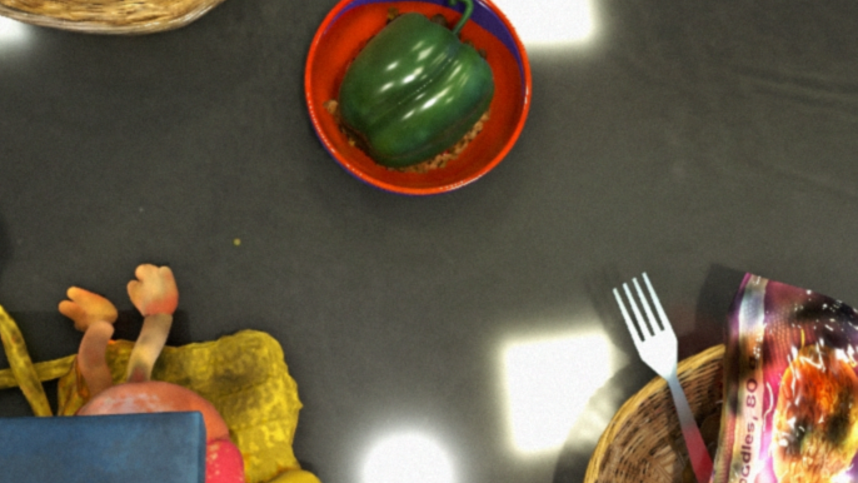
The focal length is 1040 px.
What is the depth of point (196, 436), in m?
0.360
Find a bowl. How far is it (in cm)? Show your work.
Position in the image: (327, 70)
Edges: (305, 83), (531, 83)
Size in the image = 531 - 305 = 226 px
Physical size ~ 14.0 cm
Depth = focal length * physical size / size in the image = 1040 * 14.0 / 226 = 64.4 cm
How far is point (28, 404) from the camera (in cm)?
65.0
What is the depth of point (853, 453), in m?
0.590
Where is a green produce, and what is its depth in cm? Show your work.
Position in the image: (380, 98)
Edges: (338, 120), (482, 58)
Size in the image = sqrt((482 - 338)**2 + (120 - 58)**2) = 157 px
Physical size ~ 9.2 cm
Depth = focal length * physical size / size in the image = 1040 * 9.2 / 157 = 60.9 cm
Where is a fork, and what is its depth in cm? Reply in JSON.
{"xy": [662, 353], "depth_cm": 60.5}
